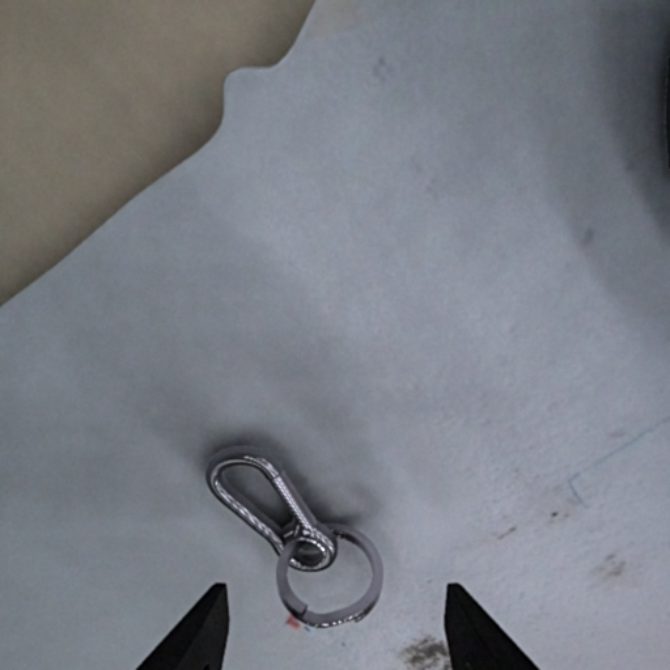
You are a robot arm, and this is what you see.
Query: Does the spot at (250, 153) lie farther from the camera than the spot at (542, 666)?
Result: no
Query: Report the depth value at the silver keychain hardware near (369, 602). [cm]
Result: 9.3 centimeters
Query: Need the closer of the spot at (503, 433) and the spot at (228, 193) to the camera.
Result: the spot at (228, 193)
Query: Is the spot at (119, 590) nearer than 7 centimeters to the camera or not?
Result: no
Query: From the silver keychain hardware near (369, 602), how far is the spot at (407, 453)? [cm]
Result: 3.8 centimeters
